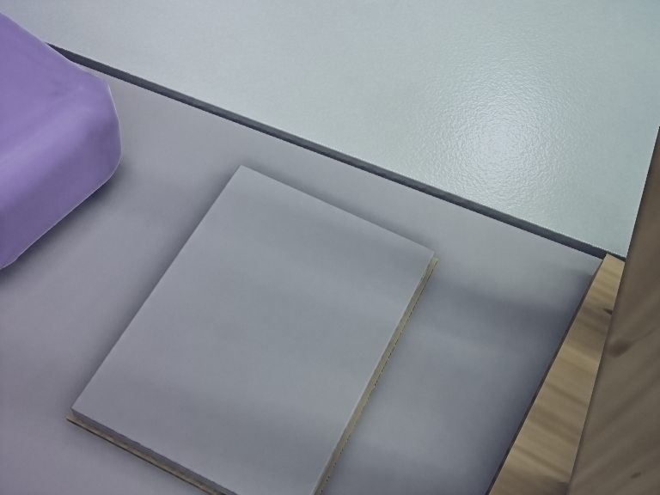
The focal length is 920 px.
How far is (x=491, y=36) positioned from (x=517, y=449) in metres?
0.259

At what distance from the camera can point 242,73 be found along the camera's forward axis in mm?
505

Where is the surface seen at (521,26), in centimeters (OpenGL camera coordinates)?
(11.2, 13.0, -54.2)

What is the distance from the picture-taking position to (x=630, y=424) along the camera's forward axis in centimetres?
26.9

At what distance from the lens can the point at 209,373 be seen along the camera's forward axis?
396 millimetres

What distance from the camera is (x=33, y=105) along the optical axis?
1.308 ft

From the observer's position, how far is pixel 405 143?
488mm

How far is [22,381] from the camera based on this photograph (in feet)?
1.315

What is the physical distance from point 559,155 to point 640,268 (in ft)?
0.955

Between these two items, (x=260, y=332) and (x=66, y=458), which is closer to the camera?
(x=66, y=458)

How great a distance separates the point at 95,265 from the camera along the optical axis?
0.434m

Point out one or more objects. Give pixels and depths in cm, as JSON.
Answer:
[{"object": "flat square slab", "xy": [303, 333], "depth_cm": 41.0}]

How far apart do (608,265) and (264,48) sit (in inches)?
8.76

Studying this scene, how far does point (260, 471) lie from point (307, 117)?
199mm

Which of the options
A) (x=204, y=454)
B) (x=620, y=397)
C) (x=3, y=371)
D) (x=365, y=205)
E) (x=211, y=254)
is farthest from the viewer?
(x=365, y=205)

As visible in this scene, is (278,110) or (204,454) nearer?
(204,454)

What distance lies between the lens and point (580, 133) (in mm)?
502

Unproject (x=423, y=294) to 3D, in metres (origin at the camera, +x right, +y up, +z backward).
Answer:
(0.044, -0.022, -0.440)
